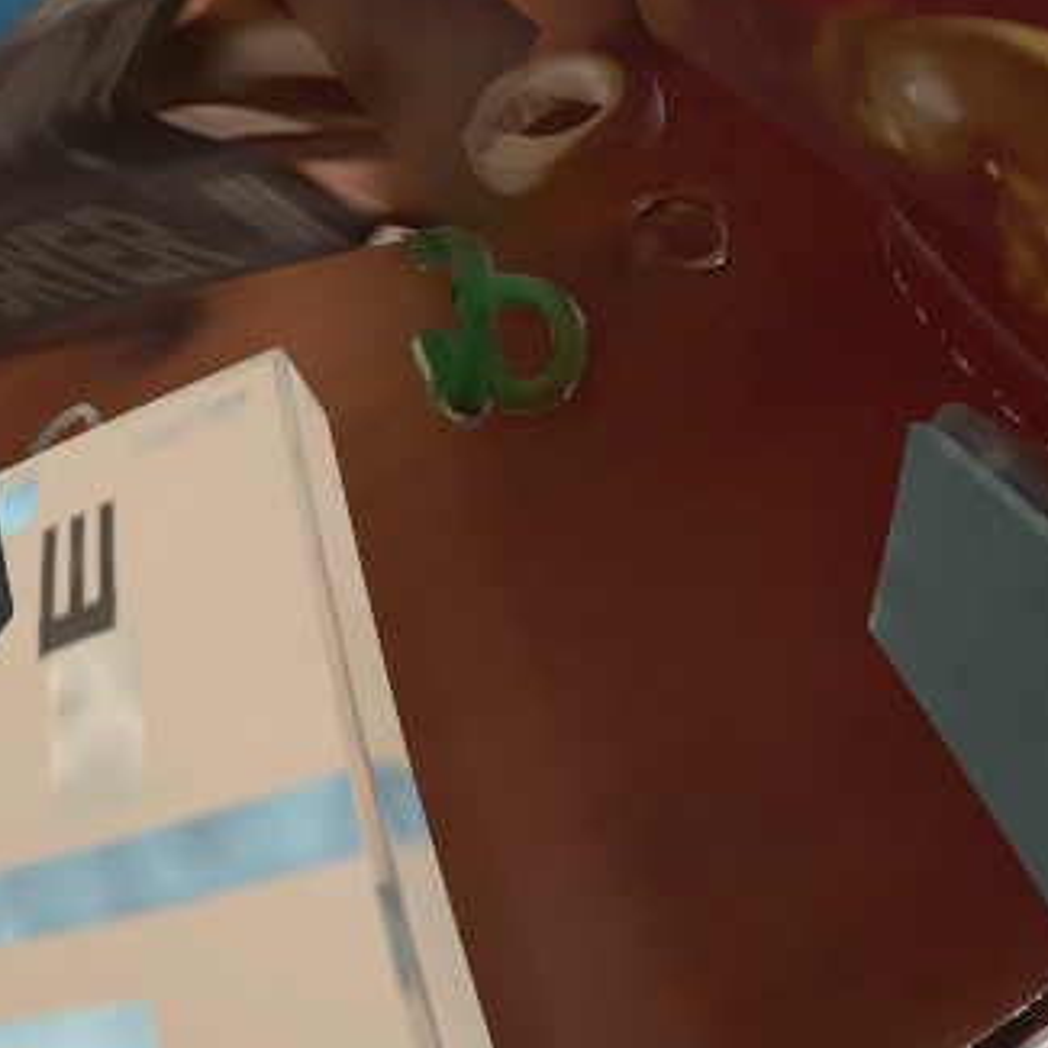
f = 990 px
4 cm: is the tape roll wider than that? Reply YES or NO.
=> YES
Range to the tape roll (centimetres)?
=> Roughly 23.0 cm.
